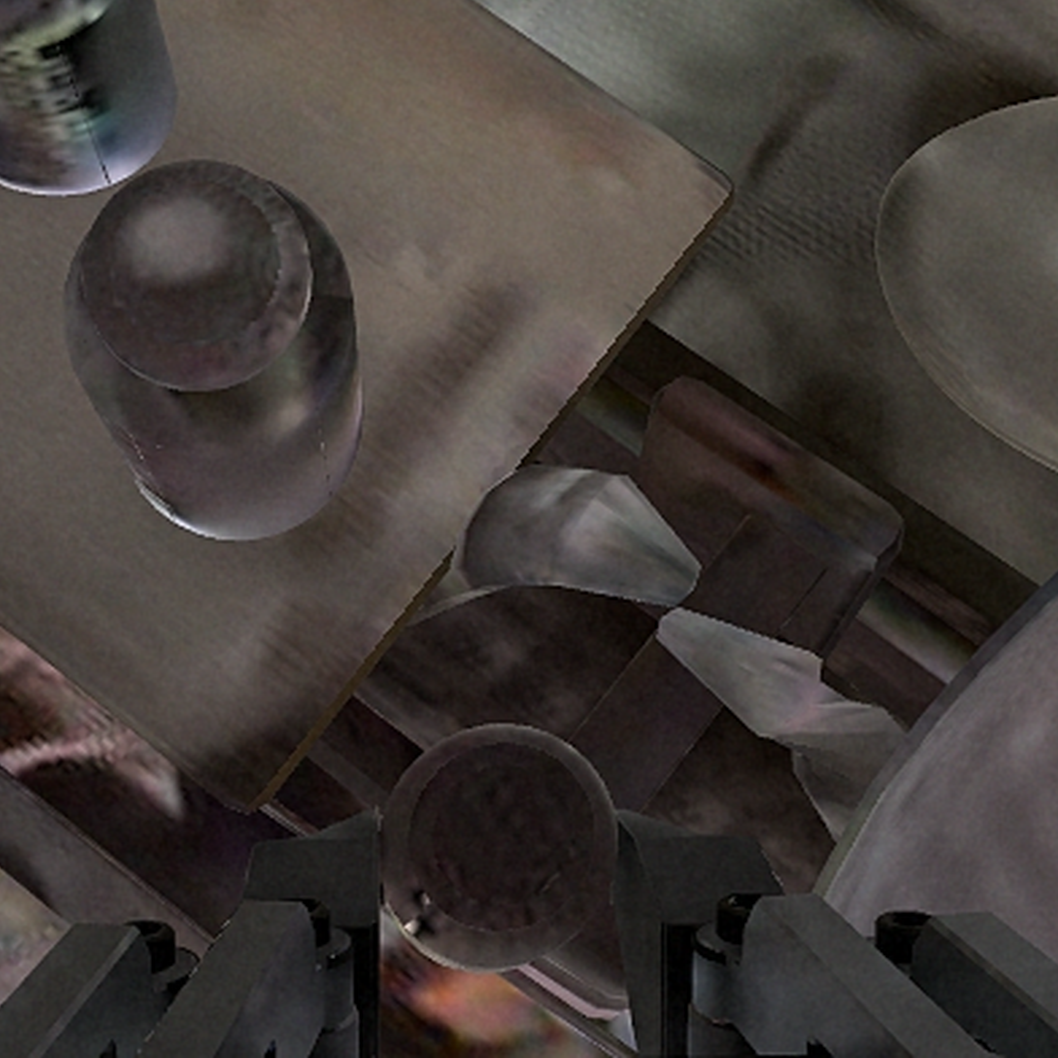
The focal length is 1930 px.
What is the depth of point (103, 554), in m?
0.37
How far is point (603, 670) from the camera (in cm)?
54.3
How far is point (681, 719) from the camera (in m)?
0.41
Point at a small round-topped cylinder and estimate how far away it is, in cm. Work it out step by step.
Location: (495, 851)
Opposite edges: (406, 936), (583, 758)
Span in pixels = √((583 - 406)² + (936 - 758)²) = 251 px
True span ≈ 2.7 cm
Depth = focal length × true span / span in pixels = 1930 × 2.7 / 251 = 20.8 cm
